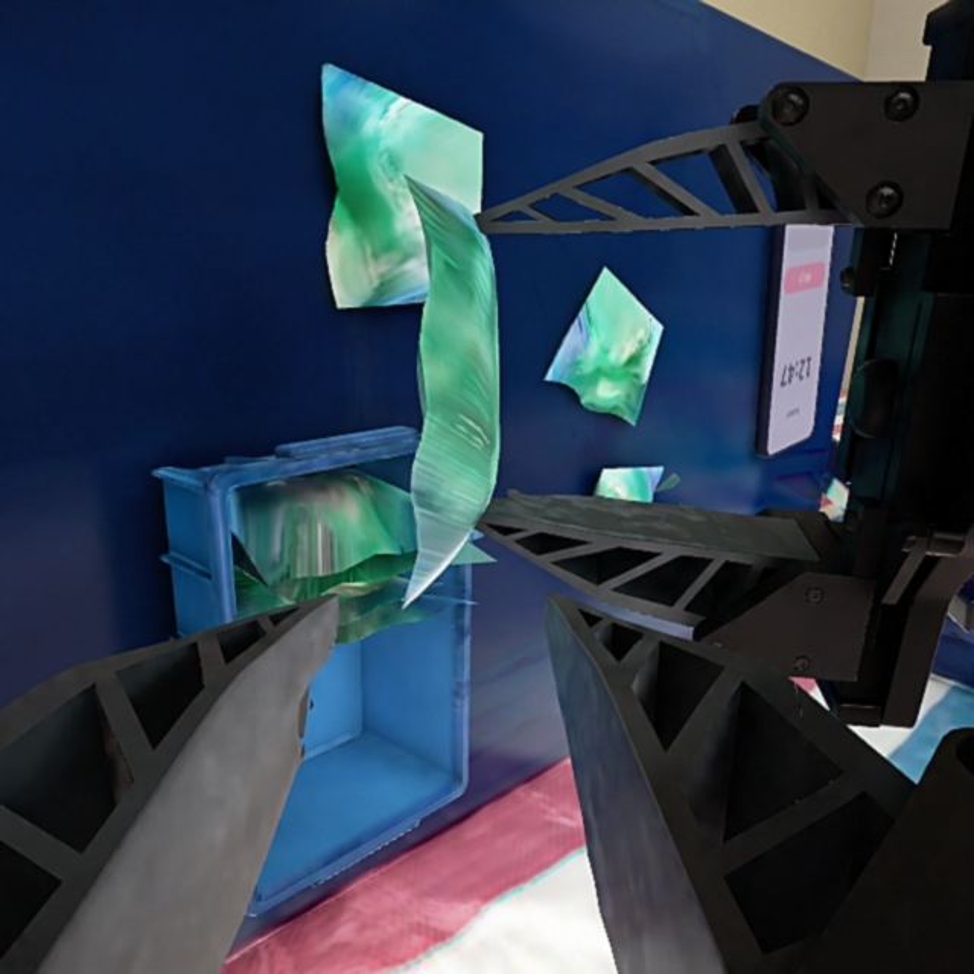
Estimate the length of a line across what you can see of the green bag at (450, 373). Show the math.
True span: about 6.8 cm
Edge pixels: (449, 563), (452, 199)
Span in pixels = sqrt((452 - 449)^2 + (563 - 199)^2) = 364 px
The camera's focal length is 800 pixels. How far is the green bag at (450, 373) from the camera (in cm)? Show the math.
Distance from the camera = focal length * true span / span in pixels = 800 * 6.8 / 364 = 14.9 cm
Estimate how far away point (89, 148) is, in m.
0.22
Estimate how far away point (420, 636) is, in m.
0.30
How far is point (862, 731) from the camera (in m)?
0.54
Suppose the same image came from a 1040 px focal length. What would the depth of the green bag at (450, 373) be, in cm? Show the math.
Distance from the camera = focal length * true span / span in pixels = 1040 * 6.8 / 364 = 19.4 cm
